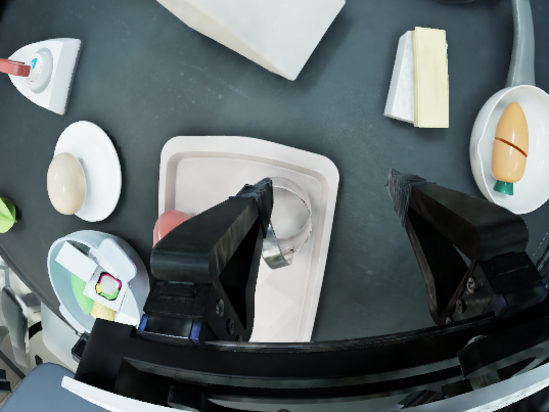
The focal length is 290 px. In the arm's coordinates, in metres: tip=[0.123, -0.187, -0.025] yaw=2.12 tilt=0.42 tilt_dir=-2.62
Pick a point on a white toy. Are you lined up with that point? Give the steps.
White toy: at (51, 64)
Going straight down, the gripper lands at: (321, 159)
Offset right in the image ≈ -0.255 m
Offset up in the image ≈ 0.110 m
Image right, in the arm's axes = (cos(yaw), sin(yaw)) = (cos(2.12), sin(2.12)) = (-0.522, 0.853)
Image up, in the arm's axes = (-sin(yaw), cos(yaw)) = (-0.853, -0.522)
Move = offset right * image right + offset up * image up = -0.255 * (-0.522, 0.853) + 0.110 * (-0.853, -0.522) = (0.039, -0.275) m
New position = tip + move = (0.123, -0.187) + (0.039, -0.275) = (0.162, -0.462) m
Distance to move = sqrt(0.039^2 + (-0.275)^2) = 0.278 m
Lined up (within 0.02 m)? 0.278 >= 0.02, so no
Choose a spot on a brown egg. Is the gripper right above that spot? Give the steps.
Brown egg: at (69, 182)
Going straight down, the gripper lands at: (321, 159)
Offset right in the image ≈ -0.230 m
Offset up in the image ≈ -0.004 m
Image right, in the arm's axes = (cos(yaw), sin(yaw)) = (cos(2.12), sin(2.12)) = (-0.522, 0.853)
Image up, in the arm's axes = (-sin(yaw), cos(yaw)) = (-0.853, -0.522)
Move = offset right * image right + offset up * image up = -0.230 * (-0.522, 0.853) + (-0.004) * (-0.853, -0.522) = (0.123, -0.194) m
New position = tip + move = (0.123, -0.187) + (0.123, -0.194) = (0.246, -0.381) m
Distance to move = sqrt(0.123^2 + (-0.194)^2) = 0.230 m
Lined up (within 0.02 m)? 0.230 >= 0.02, so no
